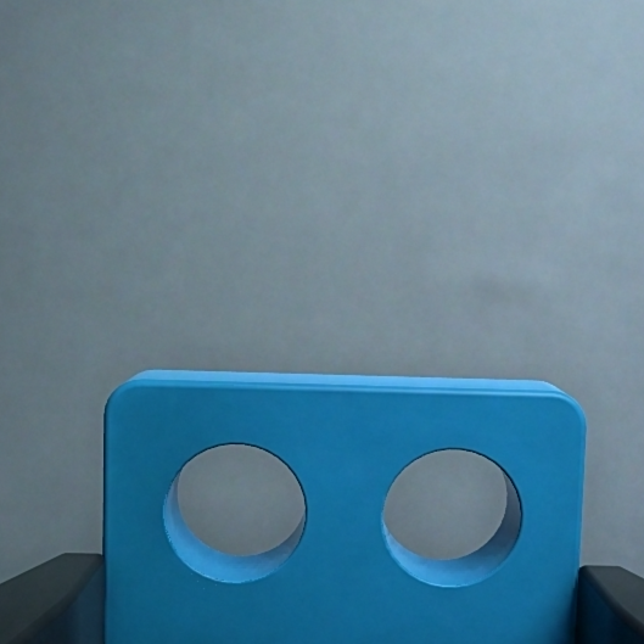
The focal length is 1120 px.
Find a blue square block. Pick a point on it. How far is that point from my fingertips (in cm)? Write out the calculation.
Where the fingertips would meet: pixel (326, 613), depth ≈ 10.8 cm
Blue square block: pixel (161, 619), depth ≈ 10.4 cm
Forward = object depth - fingertip depth = 10.4 - 10.8 = -0.4 cm
Right of the fingertips ≈ -1.5 cm
Down from the fingertips ≈ 0.0 cm
Distance = √(forward² + right² + down²) = √((-0.4)² + (-1.5)² + 0.0²) = 1.6 cm
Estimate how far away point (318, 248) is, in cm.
15.8
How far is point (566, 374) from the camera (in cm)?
16.1
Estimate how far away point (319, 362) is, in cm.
15.9
